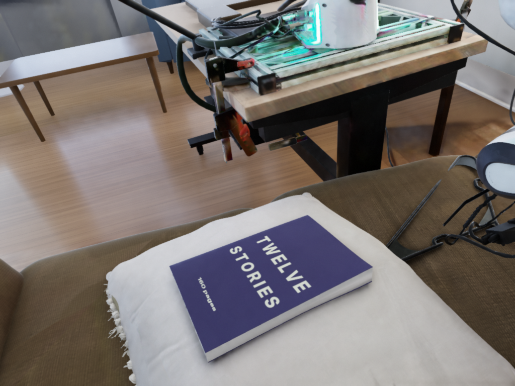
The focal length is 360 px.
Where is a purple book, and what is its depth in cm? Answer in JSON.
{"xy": [280, 275], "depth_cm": 46.6}
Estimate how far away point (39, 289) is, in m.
0.688
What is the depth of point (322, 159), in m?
1.144
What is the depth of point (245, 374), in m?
0.386
